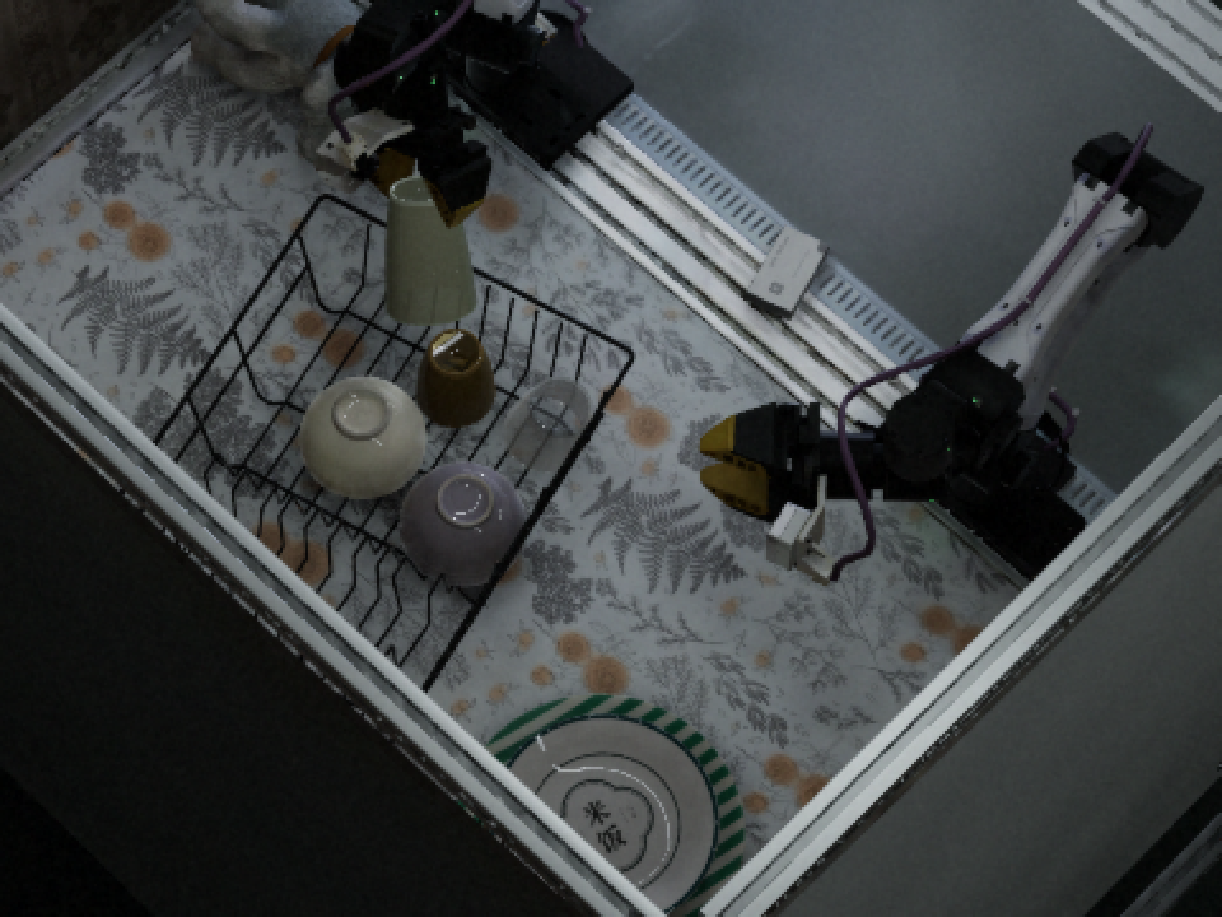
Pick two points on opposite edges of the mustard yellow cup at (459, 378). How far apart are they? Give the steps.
Physical size ≈ 6.9 cm
Opposite edges: (417, 378), (493, 378)
Size in pixels = 493 - 417 = 76 px
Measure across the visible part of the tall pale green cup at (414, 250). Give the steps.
Physical size ≈ 7.2 cm
Opposite edges: (385, 250), (467, 250)
Size in pixels = 467 - 385 = 82 px
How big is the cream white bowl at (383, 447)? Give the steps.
Physical size ≈ 11.3 cm
Opposite edges: (300, 438), (425, 438)
Size in pixels = 425 - 300 = 125 px
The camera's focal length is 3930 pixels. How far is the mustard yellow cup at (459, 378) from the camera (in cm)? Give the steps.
Distance = focal length · physical size / size in pixels = 3930 · 6.9 / 76 = 356.8 cm
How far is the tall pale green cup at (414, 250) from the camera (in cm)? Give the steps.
Distance = focal length · physical size / size in pixels = 3930 · 7.2 / 82 = 345.1 cm
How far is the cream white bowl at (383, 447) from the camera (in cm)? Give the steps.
Distance = focal length · physical size / size in pixels = 3930 · 11.3 / 125 = 355.3 cm
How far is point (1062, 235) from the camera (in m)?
3.29
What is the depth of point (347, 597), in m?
3.52
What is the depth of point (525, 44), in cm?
362.6
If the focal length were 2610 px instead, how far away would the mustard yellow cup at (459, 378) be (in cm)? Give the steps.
Distance = focal length · physical size / size in pixels = 2610 · 6.9 / 76 = 237.0 cm
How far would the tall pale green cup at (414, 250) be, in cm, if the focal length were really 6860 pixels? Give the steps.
Distance = focal length · physical size / size in pixels = 6860 · 7.2 / 82 = 602.3 cm
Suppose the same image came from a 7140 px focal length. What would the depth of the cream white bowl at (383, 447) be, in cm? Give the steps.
Distance = focal length · physical size / size in pixels = 7140 · 11.3 / 125 = 645.5 cm
